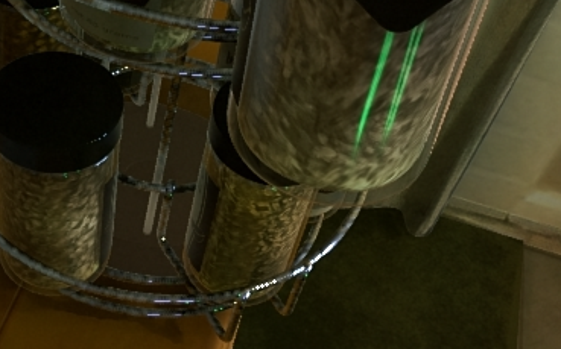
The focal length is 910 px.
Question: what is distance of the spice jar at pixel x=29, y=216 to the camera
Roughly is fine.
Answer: 31 centimetres

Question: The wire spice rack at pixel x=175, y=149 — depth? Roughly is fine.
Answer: 42 centimetres

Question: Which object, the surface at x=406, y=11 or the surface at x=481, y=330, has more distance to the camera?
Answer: the surface at x=481, y=330

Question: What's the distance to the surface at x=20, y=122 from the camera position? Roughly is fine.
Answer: 28 centimetres

